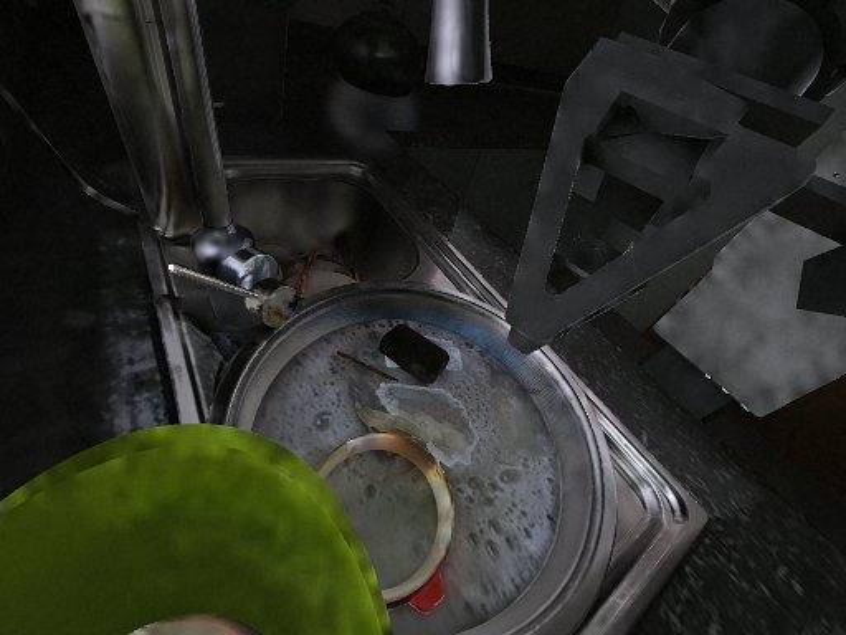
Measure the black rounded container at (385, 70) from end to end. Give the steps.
Physical size ≈ 23.3 cm
Edges: (334, 43), (421, 71)
Size in pixels = √((421 − 334)² + (71 − 43)²) = 91 px
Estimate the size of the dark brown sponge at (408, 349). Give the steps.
Physical size ≈ 7.7 cm
Edges: (386, 334), (440, 371)
Size in pixels = √((440 − 386)² + (371 − 334)²) = 65 px
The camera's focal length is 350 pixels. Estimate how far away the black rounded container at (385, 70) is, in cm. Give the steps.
Depth = focal length × physical size ÷ size in pixels = 350 × 23.3 ÷ 91 = 89.6 cm
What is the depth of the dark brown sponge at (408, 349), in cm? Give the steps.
Depth = focal length × physical size ÷ size in pixels = 350 × 7.7 ÷ 65 = 41.5 cm
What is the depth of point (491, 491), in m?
0.33
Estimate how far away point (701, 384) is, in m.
0.50
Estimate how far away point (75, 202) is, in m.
0.39
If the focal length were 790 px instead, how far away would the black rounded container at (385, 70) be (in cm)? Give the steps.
Depth = focal length × physical size ÷ size in pixels = 790 × 23.3 ÷ 91 = 202.3 cm
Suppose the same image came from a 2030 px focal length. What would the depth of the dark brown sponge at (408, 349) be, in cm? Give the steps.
Depth = focal length × physical size ÷ size in pixels = 2030 × 7.7 ÷ 65 = 240.5 cm
